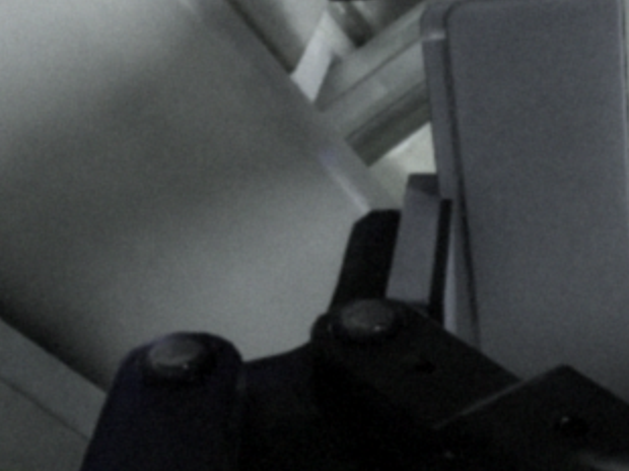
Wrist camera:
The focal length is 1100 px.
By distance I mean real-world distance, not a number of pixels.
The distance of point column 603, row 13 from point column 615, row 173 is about 21 mm.
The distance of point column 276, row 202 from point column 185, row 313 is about 62 mm.
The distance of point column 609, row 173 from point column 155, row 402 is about 65 mm.
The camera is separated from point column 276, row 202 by 421 mm.
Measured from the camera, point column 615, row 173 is 137 mm away.
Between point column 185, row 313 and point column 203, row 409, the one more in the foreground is point column 203, row 409.
